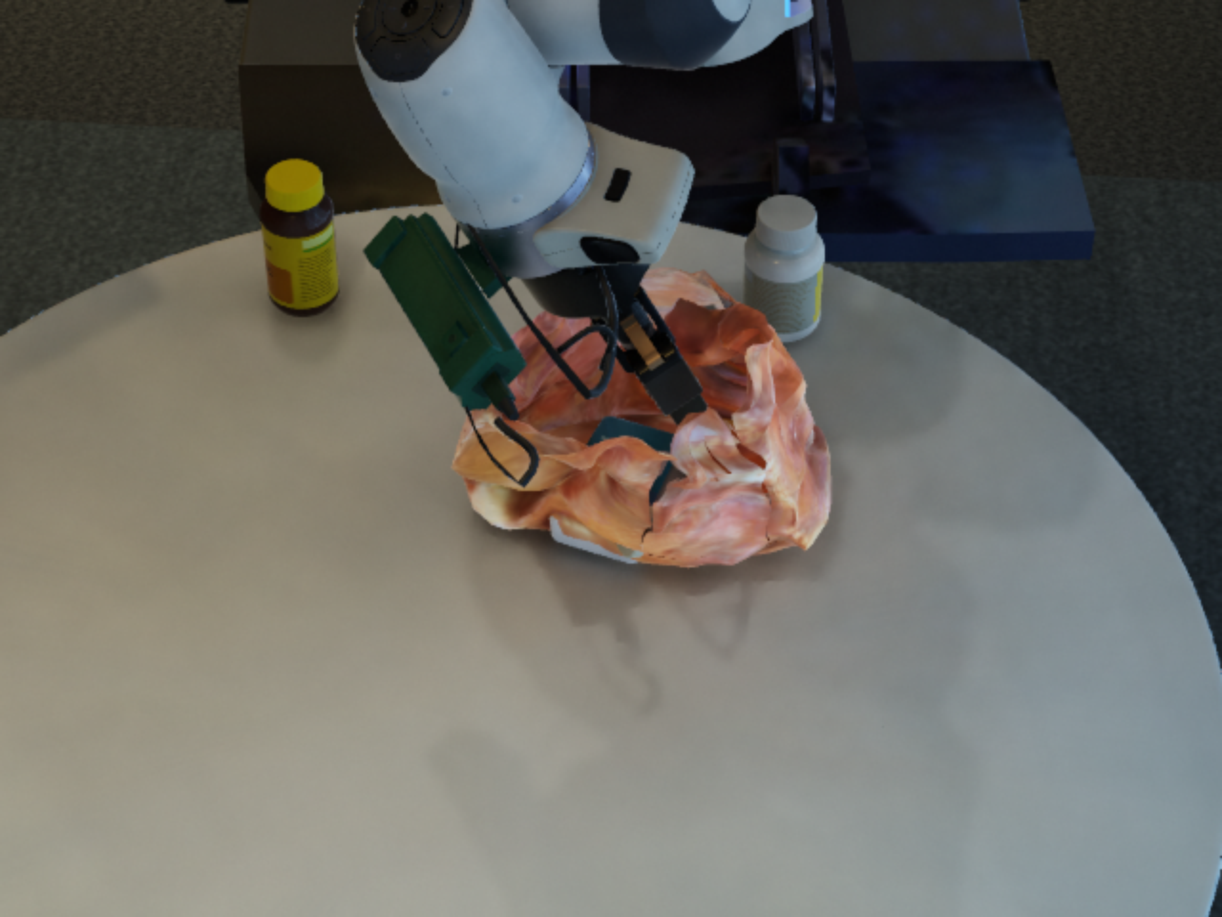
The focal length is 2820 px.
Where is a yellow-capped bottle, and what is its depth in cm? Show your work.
Location: (308, 274)
Edges: (265, 259), (335, 253)
Apparent size = √((335 - 265)² + (259 - 253)²) = 70 px
Actual size ≈ 4.8 cm
Depth = focal length × actual size / apparent size = 2820 × 4.8 / 70 = 193.4 cm
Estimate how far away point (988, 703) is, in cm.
170.8
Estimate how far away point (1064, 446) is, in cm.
186.9
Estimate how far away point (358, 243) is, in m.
2.02
